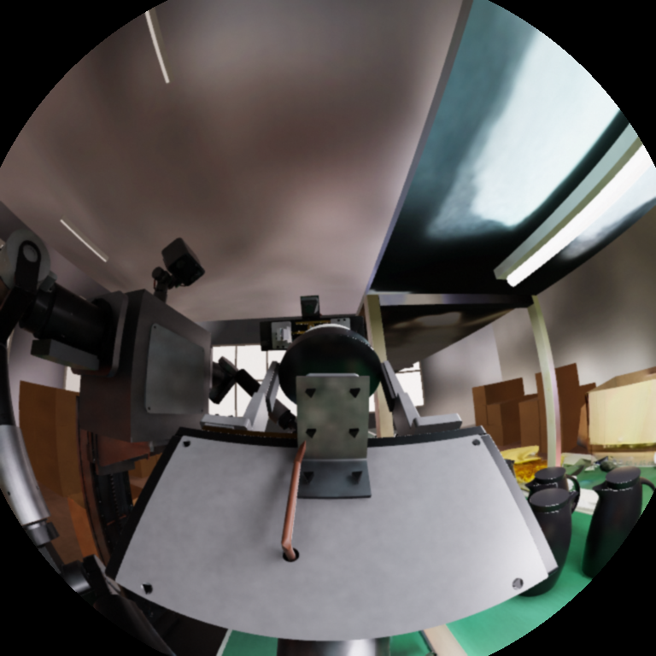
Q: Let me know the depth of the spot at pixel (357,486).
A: 7.8 cm
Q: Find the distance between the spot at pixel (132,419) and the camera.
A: 31.7 cm
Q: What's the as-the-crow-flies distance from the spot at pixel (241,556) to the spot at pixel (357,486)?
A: 4.8 cm
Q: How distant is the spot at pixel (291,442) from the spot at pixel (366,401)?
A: 3.9 cm
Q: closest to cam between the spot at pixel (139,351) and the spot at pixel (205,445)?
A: the spot at pixel (205,445)
